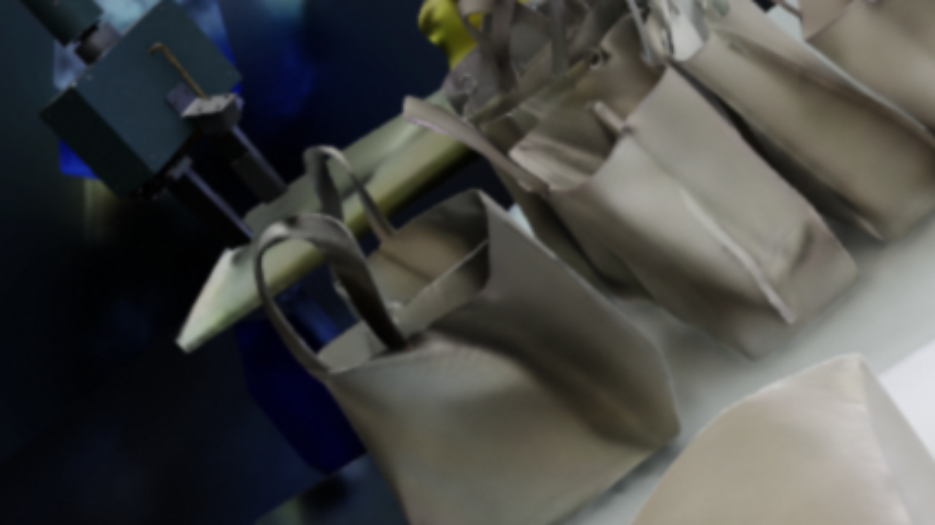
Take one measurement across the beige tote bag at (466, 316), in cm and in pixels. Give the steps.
Physical size ≈ 22.5 cm
Edge pixels: (338, 400), (558, 257)
Apparent size = √((558 - 338)² + (400 - 257)²) = 262 px
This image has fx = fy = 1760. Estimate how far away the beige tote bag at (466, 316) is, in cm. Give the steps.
Distance from the camera = focal length · physical size / apparent size = 1760 · 22.5 / 262 = 151.1 cm
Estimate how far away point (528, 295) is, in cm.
138.7
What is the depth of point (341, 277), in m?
1.373
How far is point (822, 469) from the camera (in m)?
0.974
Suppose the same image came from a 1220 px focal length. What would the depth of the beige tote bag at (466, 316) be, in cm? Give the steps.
Distance from the camera = focal length · physical size / apparent size = 1220 · 22.5 / 262 = 104.8 cm
